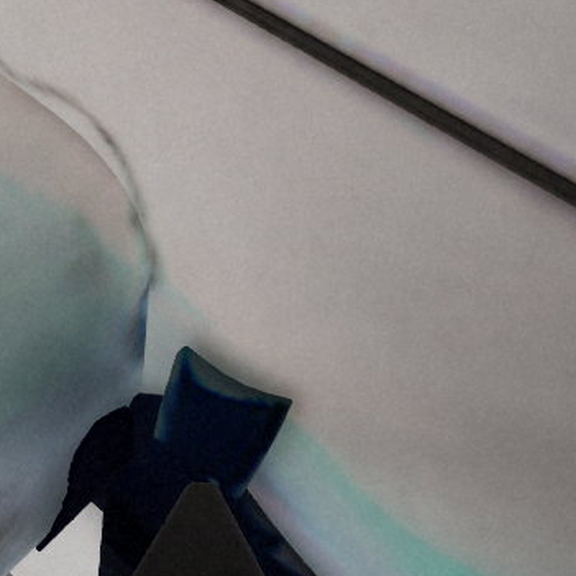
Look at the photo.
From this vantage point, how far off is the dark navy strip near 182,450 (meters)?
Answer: Estimated at 0.145 m.
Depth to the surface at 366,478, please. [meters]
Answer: The depth is 0.125 m.
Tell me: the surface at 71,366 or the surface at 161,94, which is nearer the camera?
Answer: That's the surface at 161,94.
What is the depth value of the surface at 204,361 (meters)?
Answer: About 0.128 m from the camera.
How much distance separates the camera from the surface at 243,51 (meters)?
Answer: Its depth is about 0.086 m.
